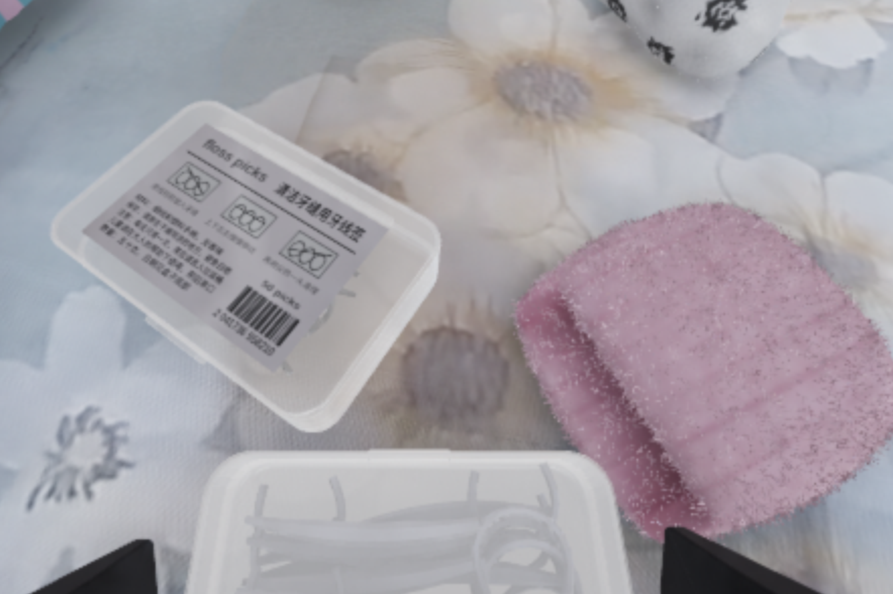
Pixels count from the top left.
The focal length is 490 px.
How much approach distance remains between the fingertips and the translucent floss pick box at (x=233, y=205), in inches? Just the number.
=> 2.0
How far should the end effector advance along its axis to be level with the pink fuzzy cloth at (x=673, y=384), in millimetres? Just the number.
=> 17
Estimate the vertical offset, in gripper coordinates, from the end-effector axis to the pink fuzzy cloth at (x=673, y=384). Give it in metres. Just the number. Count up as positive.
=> +0.026
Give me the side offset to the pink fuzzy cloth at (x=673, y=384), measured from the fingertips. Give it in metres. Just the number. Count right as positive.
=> +0.054
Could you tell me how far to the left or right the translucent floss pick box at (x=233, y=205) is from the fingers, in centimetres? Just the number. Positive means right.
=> -4.6
